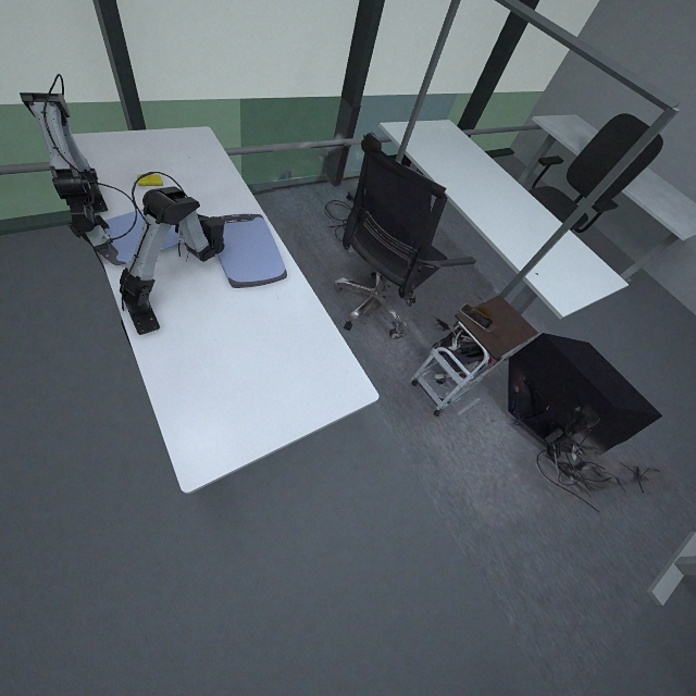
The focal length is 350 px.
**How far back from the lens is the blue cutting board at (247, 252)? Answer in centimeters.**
I'd say 142.6 centimeters.

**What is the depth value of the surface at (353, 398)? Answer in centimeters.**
About 120.8 centimeters.

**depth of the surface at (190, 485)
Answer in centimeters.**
The depth is 96.0 centimeters.

